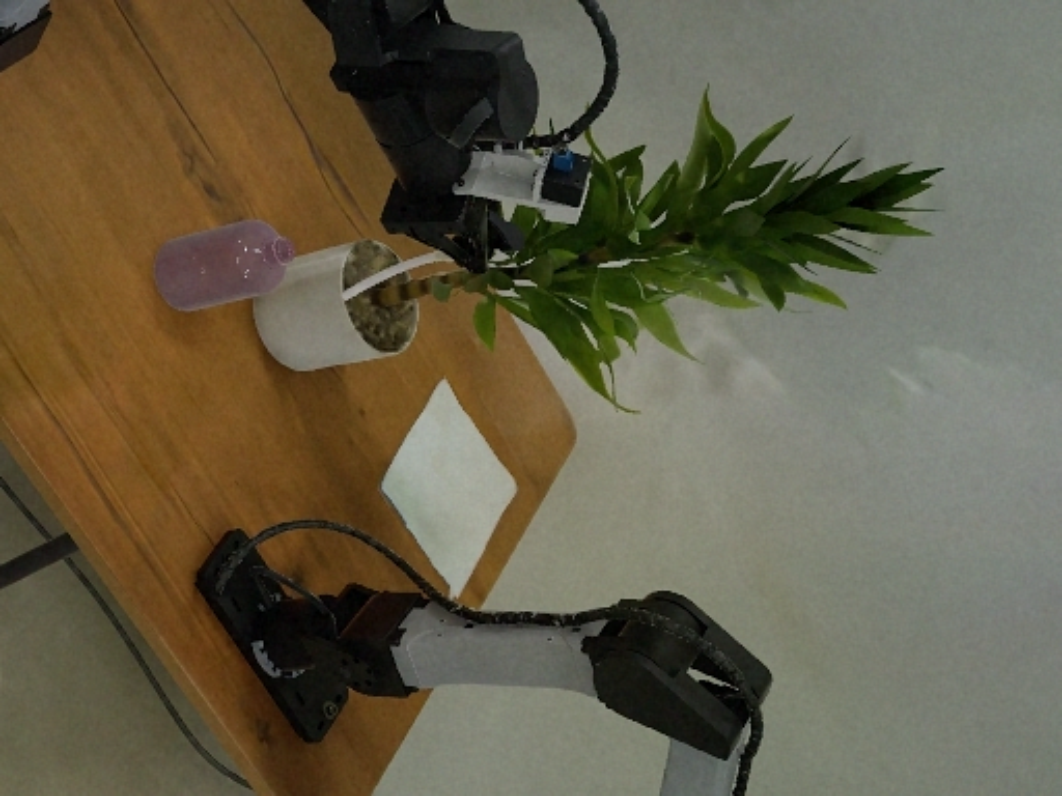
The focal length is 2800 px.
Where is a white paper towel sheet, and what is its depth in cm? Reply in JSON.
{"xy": [446, 490], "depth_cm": 268.1}
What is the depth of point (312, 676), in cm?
246.4
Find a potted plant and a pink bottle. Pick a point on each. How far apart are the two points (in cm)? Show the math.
Potted plant: pixel (743, 251), depth ≈ 224.3 cm
Pink bottle: pixel (198, 272), depth ≈ 236.9 cm
Offset across the image ≈ 45.2 cm
Depth offset = 236.9 − 224.3 = 12.6 cm
Total distance = √(offset across the image² + depth offset²) = √(45.2² + 12.6²) = 46.9 cm
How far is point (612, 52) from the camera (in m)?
1.884
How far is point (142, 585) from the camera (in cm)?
233.7
